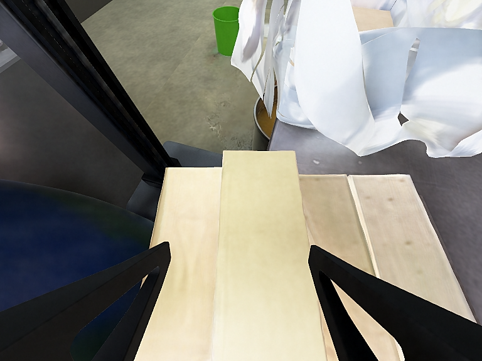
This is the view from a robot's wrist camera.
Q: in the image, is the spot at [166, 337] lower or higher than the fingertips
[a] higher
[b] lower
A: [b] lower
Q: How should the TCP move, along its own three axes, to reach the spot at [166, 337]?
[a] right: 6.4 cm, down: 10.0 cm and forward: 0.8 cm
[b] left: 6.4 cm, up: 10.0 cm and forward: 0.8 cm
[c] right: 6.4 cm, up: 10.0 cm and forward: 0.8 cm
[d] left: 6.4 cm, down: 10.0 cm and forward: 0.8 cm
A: [d] left: 6.4 cm, down: 10.0 cm and forward: 0.8 cm
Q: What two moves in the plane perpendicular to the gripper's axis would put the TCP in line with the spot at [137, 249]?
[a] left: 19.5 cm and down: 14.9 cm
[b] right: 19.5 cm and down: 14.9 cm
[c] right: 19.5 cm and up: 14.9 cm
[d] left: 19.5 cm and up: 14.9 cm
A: [a] left: 19.5 cm and down: 14.9 cm
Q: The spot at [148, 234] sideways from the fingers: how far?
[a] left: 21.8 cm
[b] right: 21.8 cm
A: [a] left: 21.8 cm
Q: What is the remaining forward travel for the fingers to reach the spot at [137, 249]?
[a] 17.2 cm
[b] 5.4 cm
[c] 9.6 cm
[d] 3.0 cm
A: [a] 17.2 cm
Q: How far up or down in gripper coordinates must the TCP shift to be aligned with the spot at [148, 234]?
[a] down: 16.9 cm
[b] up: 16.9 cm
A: [a] down: 16.9 cm
